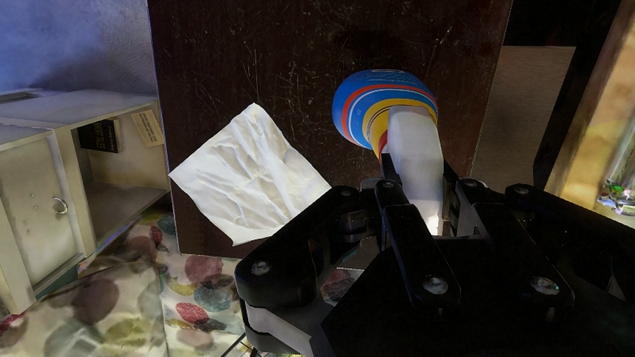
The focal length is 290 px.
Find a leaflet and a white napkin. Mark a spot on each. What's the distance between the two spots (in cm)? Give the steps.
Leaflet: at (150, 137), depth: about 121.6 cm
White napkin: at (251, 196), depth: about 47.6 cm
Gap in the image plane: about 66.7 cm
Depth gap = 121.6 - 47.6 = 74.0 cm
Total distance = sqrt(gap in the image plane^2 + depth gap^2) = sqrt(66.7^2 + 74.0^2) = 99.6 cm
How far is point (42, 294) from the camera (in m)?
0.884
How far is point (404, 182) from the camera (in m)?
0.139
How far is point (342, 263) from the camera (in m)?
0.513
